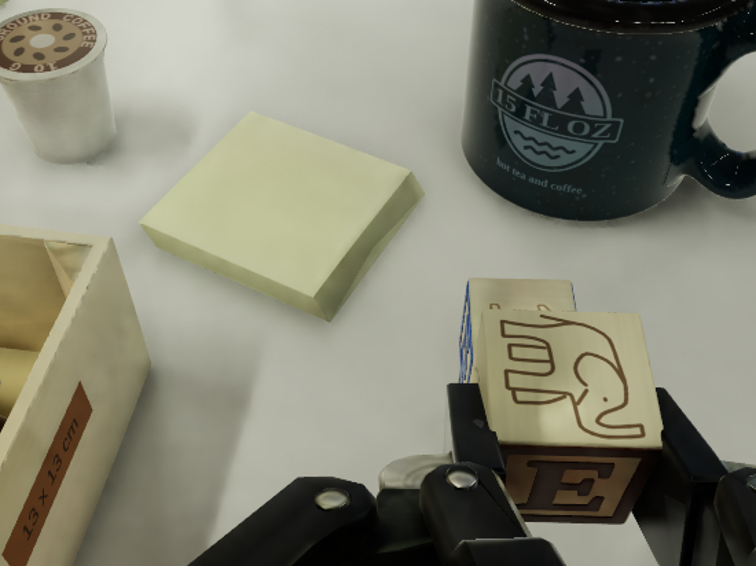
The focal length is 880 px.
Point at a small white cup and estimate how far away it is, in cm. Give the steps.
Location: (77, 129)
Opposite edges: (38, 9), (52, 163)
Size in pixels = √((52 - 38)² + (163 - 9)²) = 155 px
True size ≈ 6.0 cm
Distance from the camera = focal length × true size / size in pixels = 880 × 6.0 / 155 = 34.1 cm
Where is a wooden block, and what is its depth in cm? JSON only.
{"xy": [550, 421], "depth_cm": 14.8}
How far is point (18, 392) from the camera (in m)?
0.285
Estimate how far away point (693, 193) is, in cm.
35.8
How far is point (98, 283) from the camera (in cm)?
24.6
